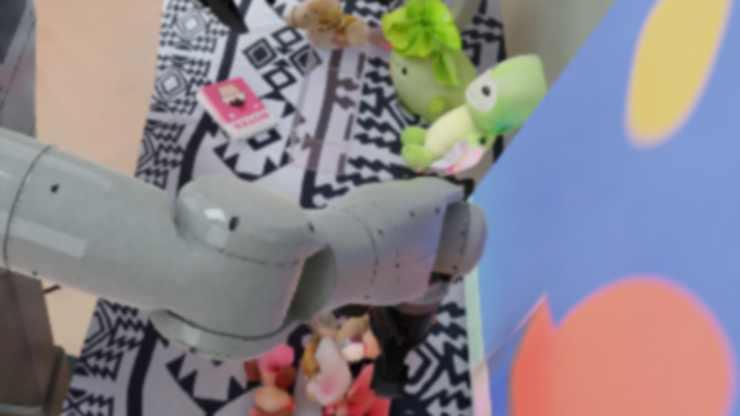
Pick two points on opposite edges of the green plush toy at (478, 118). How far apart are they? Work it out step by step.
True span ≈ 23.7 cm
Edges: (409, 167), (542, 74)
Apparent span = sqrt((542 - 409)^2 + (167 - 74)^2) = 162 px
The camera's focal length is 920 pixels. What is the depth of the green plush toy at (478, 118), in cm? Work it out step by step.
Depth = focal length * true span / apparent span = 920 * 23.7 / 162 = 134.6 cm
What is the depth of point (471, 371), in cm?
121.4
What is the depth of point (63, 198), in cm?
60.2
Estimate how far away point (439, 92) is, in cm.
142.3
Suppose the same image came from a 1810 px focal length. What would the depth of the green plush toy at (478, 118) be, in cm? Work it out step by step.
Depth = focal length * true span / apparent span = 1810 * 23.7 / 162 = 264.8 cm
